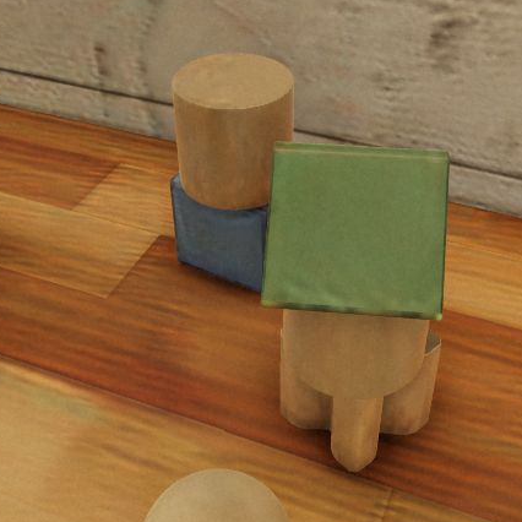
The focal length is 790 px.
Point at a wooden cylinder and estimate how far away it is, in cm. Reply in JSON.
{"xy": [212, 150], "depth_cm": 18.4}
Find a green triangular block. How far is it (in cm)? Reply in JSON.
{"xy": [351, 260], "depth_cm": 12.7}
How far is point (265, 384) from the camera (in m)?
0.188
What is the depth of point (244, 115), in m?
0.179
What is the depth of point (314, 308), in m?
0.127
